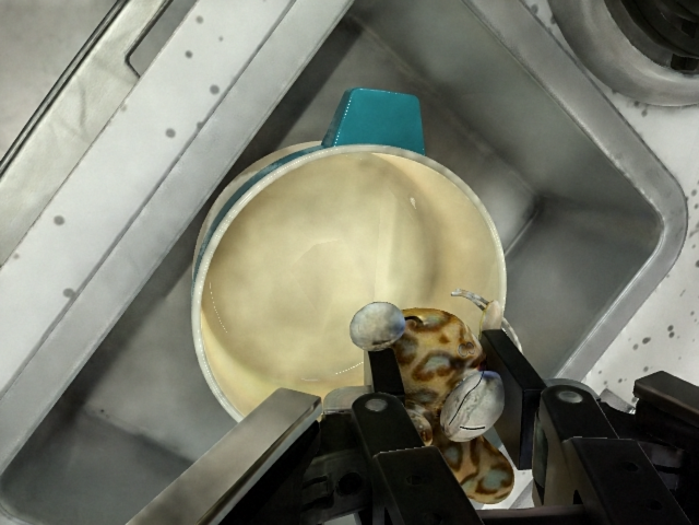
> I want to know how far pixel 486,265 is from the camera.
24.1 centimetres.
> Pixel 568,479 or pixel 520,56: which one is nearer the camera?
Pixel 568,479.
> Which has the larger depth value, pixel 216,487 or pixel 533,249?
Pixel 533,249.
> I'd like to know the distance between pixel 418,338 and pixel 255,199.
12.7 centimetres.
